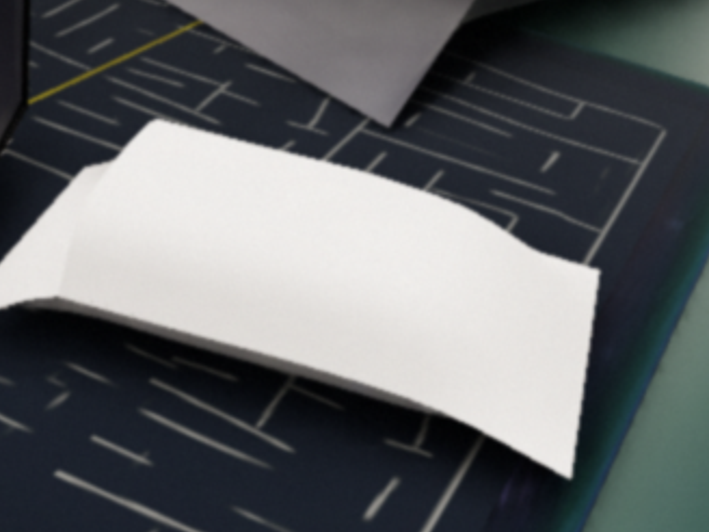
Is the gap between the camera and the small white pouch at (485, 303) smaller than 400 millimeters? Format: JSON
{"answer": true}
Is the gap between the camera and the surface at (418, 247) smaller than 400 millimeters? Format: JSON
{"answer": true}
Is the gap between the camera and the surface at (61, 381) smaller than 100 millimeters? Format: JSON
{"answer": false}
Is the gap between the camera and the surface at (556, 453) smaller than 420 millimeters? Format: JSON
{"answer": true}
